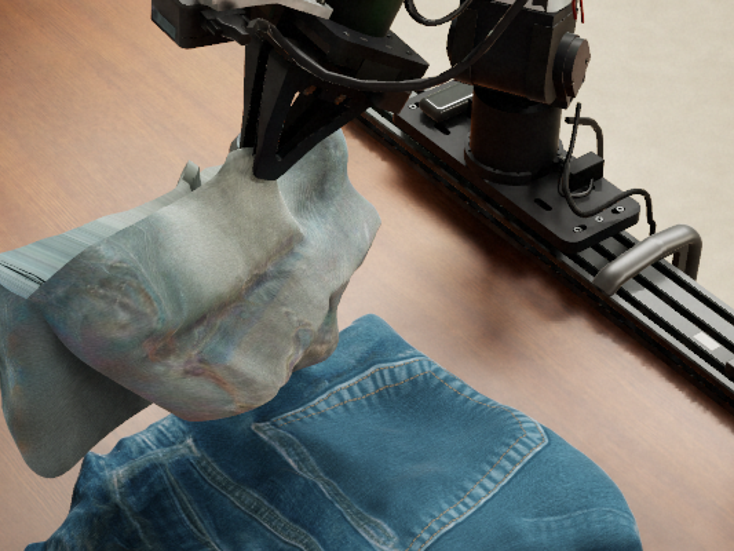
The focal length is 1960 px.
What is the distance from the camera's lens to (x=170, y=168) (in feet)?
4.724

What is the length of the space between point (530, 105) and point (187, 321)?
41.2 cm

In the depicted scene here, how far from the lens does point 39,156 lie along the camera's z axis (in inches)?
57.00

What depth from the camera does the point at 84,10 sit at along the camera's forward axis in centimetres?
160.6

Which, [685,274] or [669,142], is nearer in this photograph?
[685,274]

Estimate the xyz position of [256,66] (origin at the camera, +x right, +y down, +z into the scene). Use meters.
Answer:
(-0.059, -0.111, 1.042)

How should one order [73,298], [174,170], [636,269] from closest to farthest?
[73,298], [636,269], [174,170]

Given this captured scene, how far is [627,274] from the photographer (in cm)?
130.9

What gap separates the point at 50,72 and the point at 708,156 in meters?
1.406

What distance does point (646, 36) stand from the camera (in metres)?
2.976

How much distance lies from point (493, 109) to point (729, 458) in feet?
0.945

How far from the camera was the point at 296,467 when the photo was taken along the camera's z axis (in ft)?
3.758

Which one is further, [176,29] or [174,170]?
[174,170]

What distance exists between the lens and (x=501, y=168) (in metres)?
1.359

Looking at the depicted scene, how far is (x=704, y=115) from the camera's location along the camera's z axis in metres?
2.818

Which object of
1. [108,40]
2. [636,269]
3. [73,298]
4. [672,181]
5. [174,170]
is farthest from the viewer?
[672,181]

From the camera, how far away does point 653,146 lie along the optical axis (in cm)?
275.4

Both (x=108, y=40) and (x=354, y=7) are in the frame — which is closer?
(x=354, y=7)

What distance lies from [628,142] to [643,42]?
0.267 meters

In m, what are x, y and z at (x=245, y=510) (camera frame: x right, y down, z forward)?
(-0.070, 0.135, 1.126)

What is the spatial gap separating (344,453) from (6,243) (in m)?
0.343

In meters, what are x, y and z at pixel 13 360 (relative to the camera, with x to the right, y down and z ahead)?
(-0.183, 0.044, 1.010)

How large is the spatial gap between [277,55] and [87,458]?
0.274 m
